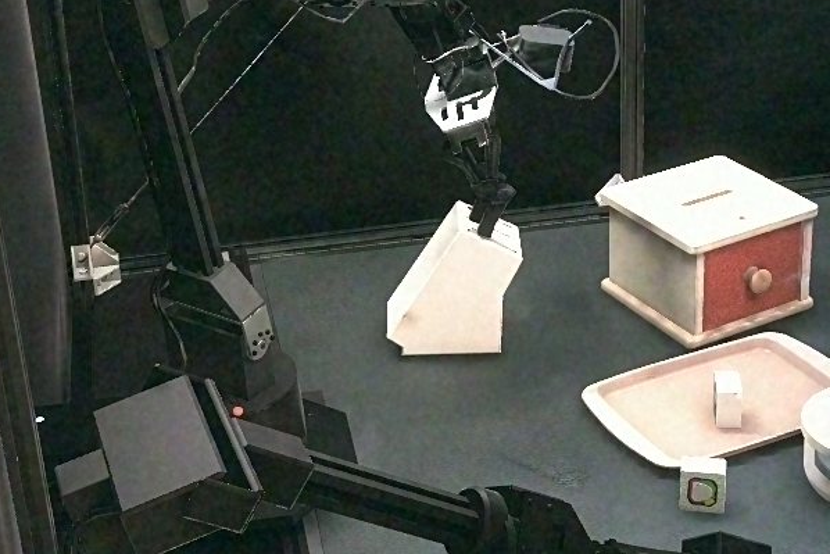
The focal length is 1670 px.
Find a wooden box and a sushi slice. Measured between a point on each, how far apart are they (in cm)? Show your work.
Wooden box: pixel (668, 235), depth ≈ 155.4 cm
Sushi slice: pixel (707, 494), depth ≈ 134.0 cm
Difference across the image ≈ 20.7 cm
Depth difference = 155.4 - 134.0 = 21.4 cm
Straight-line distance = sqrt(difference across the image^2 + depth difference^2) = sqrt(20.7^2 + 21.4^2) = 29.8 cm
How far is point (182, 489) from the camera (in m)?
0.738
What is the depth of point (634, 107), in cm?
178.2
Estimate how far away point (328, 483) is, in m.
0.803
